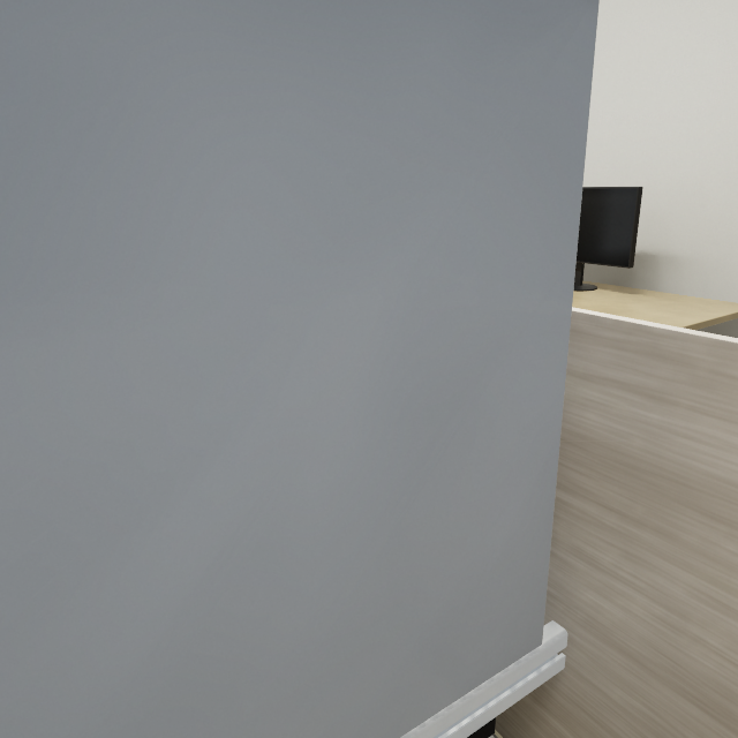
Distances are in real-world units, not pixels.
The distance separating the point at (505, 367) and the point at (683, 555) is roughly 0.170 m.
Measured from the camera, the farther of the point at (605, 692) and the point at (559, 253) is the point at (605, 692).
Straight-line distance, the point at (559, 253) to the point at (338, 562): 0.218 m.
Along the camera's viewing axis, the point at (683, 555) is 0.369 m out.
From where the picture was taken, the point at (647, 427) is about 0.373 m away.
